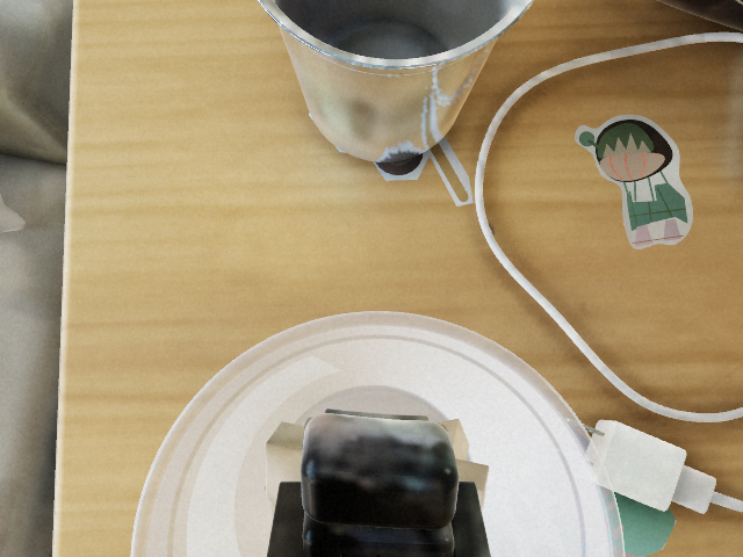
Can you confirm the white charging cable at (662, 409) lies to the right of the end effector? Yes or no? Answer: Yes
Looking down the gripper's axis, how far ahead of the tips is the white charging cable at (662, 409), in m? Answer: About 0.150 metres
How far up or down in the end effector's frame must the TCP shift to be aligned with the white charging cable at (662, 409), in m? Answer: Down: 0.066 metres
